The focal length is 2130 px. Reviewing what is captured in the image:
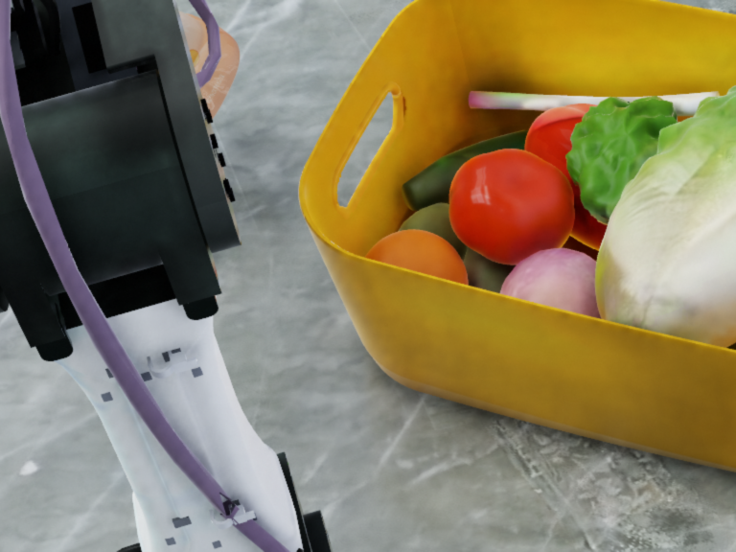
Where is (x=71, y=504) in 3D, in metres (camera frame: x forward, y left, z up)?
(1.114, 0.155, -0.119)

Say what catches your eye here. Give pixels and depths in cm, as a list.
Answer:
- tomato (517, 223): 108.9 cm
- spring onion (507, 103): 118.0 cm

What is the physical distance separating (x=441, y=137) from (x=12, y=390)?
277mm

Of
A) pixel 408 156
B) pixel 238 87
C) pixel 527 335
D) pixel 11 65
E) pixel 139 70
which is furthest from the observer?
pixel 238 87

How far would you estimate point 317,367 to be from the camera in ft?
3.766

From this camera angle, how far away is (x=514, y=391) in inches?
42.31

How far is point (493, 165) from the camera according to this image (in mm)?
1103

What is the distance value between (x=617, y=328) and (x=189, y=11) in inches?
18.53

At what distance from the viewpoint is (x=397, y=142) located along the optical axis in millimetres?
1165

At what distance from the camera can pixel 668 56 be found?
3.749ft

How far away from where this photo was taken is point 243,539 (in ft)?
2.746

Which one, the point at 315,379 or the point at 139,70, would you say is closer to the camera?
the point at 139,70

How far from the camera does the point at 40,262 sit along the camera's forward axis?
0.677 meters

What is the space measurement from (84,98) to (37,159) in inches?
1.09

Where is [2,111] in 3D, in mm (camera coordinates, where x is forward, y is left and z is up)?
(627, 107, 48)

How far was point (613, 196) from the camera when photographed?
109.4cm

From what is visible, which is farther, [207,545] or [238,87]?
[238,87]

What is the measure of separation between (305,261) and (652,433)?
244 millimetres
